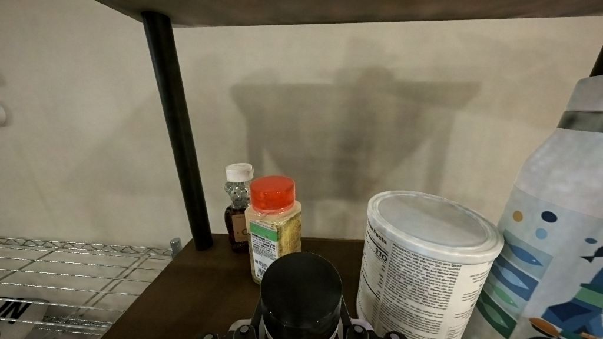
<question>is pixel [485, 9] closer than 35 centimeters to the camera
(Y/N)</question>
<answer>Y.</answer>
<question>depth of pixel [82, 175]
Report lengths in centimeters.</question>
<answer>Roughly 47.5 centimeters from the viewpoint.</answer>
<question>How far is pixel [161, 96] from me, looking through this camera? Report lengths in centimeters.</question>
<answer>It's roughly 24.3 centimeters from the lens.</answer>
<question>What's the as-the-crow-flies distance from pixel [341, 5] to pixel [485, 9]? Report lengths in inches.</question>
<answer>I'd say 6.4 inches.</answer>
